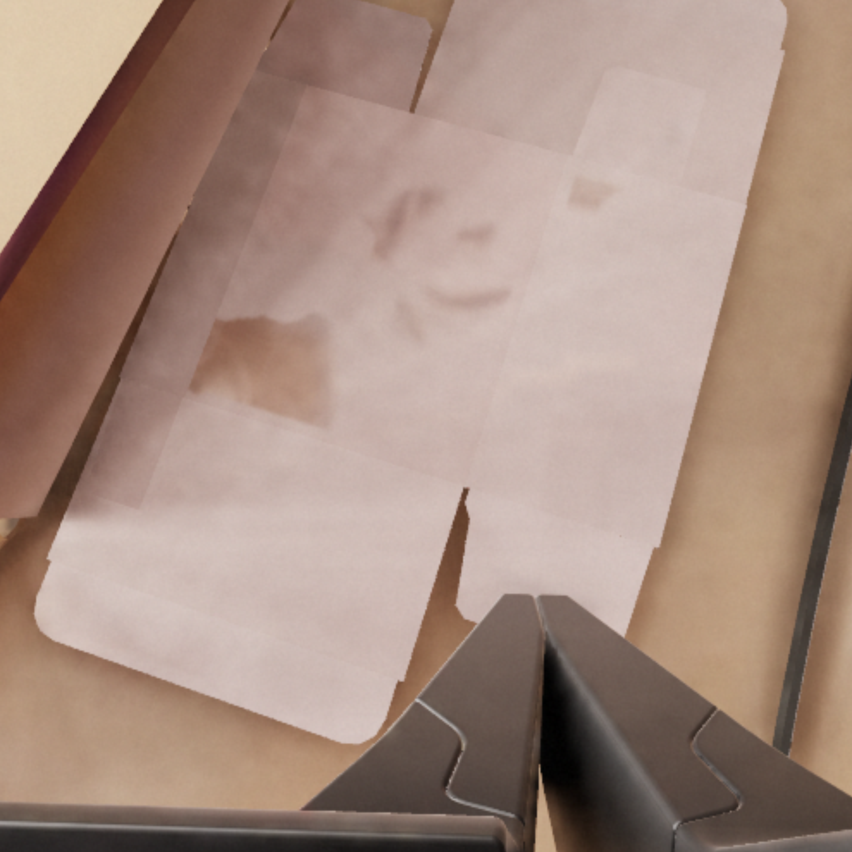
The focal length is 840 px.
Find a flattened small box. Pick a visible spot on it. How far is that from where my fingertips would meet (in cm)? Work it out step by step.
Where the fingertips would meet: at (529, 635), depth ≈ 10.8 cm
Flattened small box: at (441, 341), depth ≈ 18.9 cm
Ahead = object depth − fingertip depth = 18.9 − 10.8 = 8.1 cm
Right of the fingertips ≈ -1.1 cm
Down from the fingertips ≈ -4.1 cm
Distance = √(ahead² + right² + down²) = √(8.1² + (-1.1)² + (-4.1)²) = 9.1 cm
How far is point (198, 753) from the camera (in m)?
0.17
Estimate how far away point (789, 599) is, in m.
0.18
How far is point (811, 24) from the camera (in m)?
0.21
